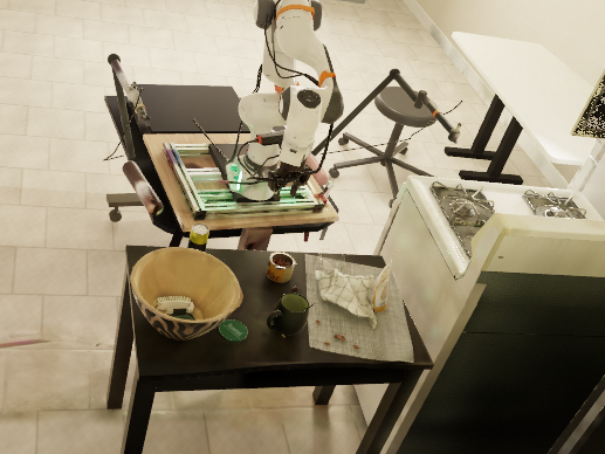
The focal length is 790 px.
camera-to-gray woven placemat at (392, 338) distance: 2.47 m
the orange food pouch at (380, 289) camera range: 2.51 m
sensor-to-point (226, 311) distance: 2.17 m
